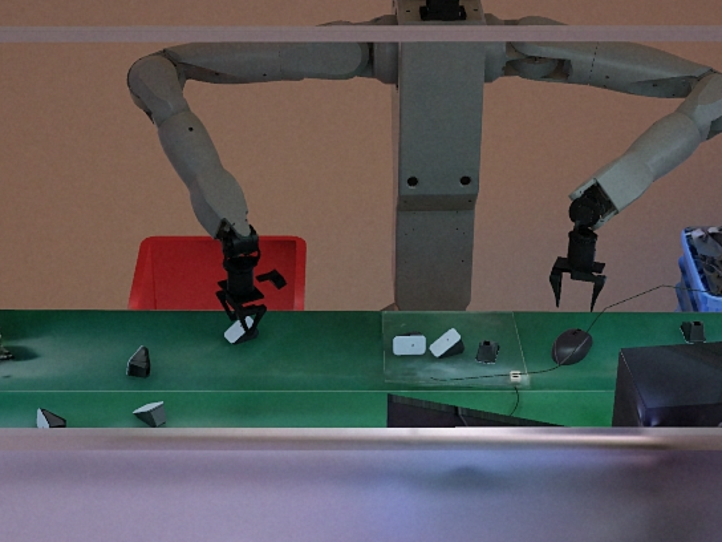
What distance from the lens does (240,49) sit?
3.721 meters

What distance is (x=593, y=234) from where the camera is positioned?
11.675 feet

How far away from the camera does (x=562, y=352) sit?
143.58 inches

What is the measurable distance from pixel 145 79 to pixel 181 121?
0.130m

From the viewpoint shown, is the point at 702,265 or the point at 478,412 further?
the point at 702,265

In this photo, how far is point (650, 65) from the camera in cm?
370.5

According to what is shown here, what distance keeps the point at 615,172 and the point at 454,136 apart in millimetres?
402

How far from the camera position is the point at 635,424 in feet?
9.571

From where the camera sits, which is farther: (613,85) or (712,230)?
(712,230)

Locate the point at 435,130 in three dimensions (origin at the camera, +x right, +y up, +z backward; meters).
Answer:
(0.167, 0.311, -3.739)

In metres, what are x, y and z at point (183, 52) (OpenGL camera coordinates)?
(-0.394, 0.485, -3.737)

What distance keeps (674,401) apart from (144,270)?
1.764 m

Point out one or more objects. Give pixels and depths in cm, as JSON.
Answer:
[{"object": "small grey tapered block", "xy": [146, 415], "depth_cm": 344.5}, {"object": "dark grey computer mouse", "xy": [566, 343], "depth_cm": 365.5}]

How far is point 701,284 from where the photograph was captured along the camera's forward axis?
4.042 m

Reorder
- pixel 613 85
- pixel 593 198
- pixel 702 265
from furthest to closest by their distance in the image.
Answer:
pixel 702 265, pixel 613 85, pixel 593 198

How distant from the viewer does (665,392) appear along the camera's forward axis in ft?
9.444

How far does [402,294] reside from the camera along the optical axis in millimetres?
4036

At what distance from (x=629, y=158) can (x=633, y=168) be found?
0.070 feet
